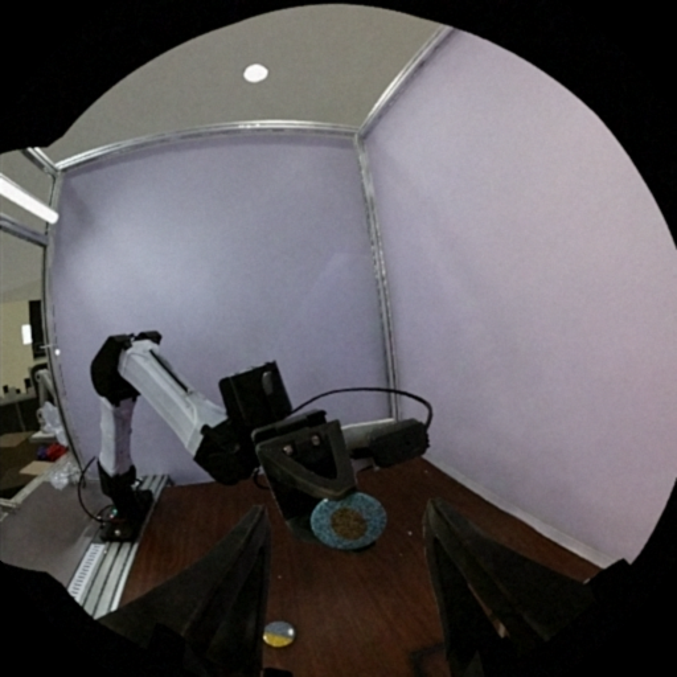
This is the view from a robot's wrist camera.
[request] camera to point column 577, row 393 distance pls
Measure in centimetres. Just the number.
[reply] 30.1
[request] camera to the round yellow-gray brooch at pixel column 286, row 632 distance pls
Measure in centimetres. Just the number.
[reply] 21.1
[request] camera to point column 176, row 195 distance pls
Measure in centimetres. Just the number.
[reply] 63.1
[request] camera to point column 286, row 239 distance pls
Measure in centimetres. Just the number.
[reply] 74.5
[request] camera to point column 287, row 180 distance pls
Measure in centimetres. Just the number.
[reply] 73.5
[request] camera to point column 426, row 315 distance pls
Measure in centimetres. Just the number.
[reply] 66.2
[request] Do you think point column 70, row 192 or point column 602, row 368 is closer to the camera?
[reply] point column 602, row 368
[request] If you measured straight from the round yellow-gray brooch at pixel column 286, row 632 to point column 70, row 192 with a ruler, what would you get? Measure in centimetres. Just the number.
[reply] 118.5
